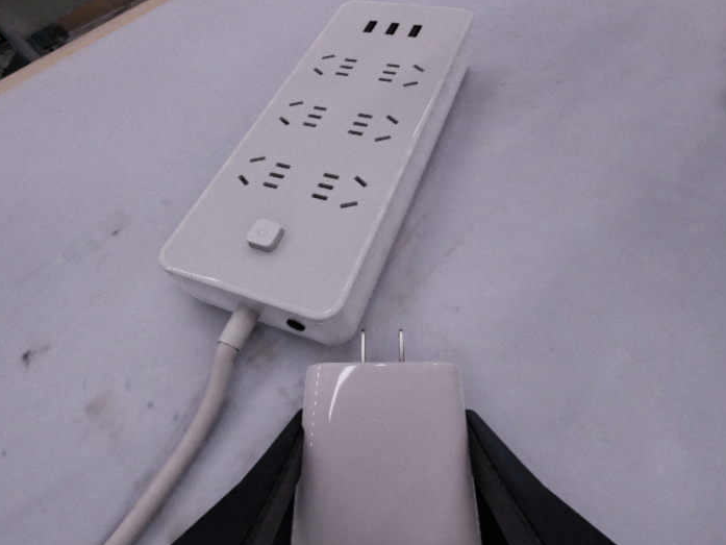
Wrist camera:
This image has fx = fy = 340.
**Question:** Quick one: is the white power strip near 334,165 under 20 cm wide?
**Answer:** yes

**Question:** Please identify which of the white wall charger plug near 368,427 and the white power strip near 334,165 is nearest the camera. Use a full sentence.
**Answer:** Comparing how far the white wall charger plug near 368,427 and the white power strip near 334,165 are from the camera, the nearer is the white wall charger plug.

